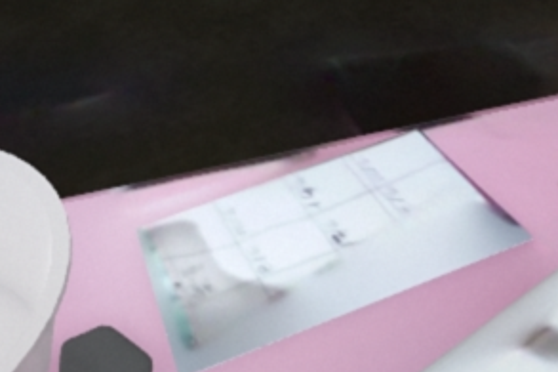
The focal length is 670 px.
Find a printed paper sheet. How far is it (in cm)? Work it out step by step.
Location: (290, 268)
Opposite edges: (158, 304), (472, 179)
Apparent size = sqrt((472 - 158)^2 + (304 - 179)^2) = 338 px
Physical size ≈ 14.8 cm
Distance = focal length * physical size / apparent size = 670 * 14.8 / 338 = 29.3 cm
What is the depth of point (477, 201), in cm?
28.9
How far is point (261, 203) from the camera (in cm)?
29.9
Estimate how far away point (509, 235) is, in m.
0.273
